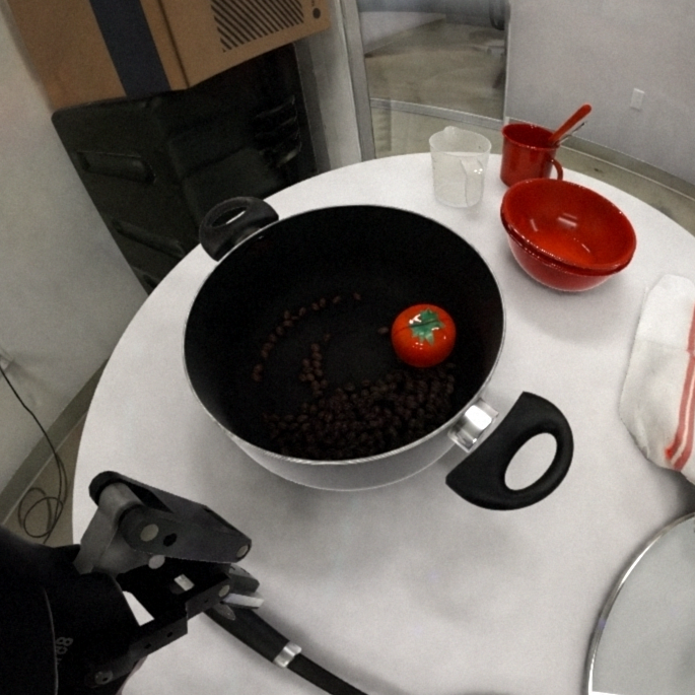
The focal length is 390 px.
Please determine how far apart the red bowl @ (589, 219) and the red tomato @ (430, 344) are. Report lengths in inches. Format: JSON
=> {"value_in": 11.5}
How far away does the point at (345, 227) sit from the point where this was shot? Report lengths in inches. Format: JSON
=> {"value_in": 14.6}
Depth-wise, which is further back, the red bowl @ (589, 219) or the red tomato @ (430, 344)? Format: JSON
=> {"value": "red bowl"}
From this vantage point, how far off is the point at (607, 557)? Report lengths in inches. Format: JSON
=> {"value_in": 9.4}
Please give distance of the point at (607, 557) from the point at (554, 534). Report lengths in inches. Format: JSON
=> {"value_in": 2.2}
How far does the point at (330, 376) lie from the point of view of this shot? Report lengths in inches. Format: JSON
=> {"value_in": 14.6}
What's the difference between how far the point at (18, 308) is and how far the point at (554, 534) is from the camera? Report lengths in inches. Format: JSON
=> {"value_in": 25.3}
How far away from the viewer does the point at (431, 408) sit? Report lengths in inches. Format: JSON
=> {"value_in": 12.8}
